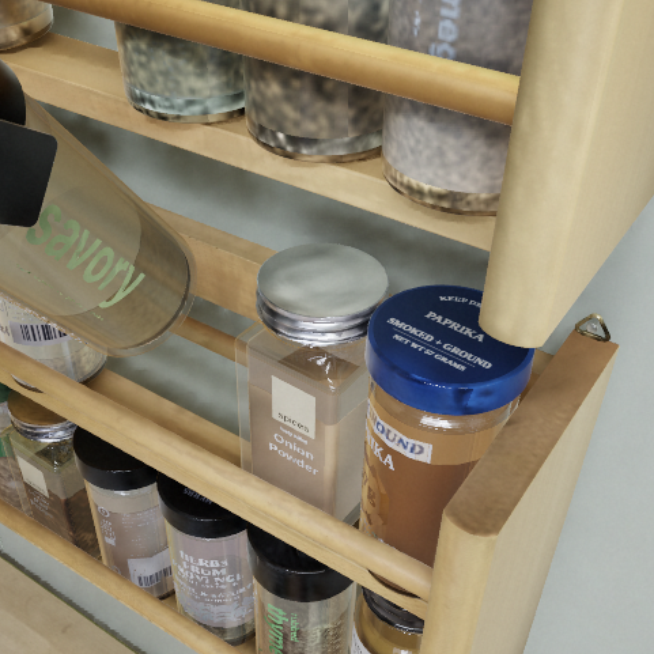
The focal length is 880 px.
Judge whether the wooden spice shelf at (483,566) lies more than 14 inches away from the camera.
no

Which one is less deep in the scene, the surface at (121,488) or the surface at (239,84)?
surface at (239,84)

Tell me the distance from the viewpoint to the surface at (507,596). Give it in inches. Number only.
11.4

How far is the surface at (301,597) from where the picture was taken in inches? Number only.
14.3

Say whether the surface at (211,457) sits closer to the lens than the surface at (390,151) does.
no

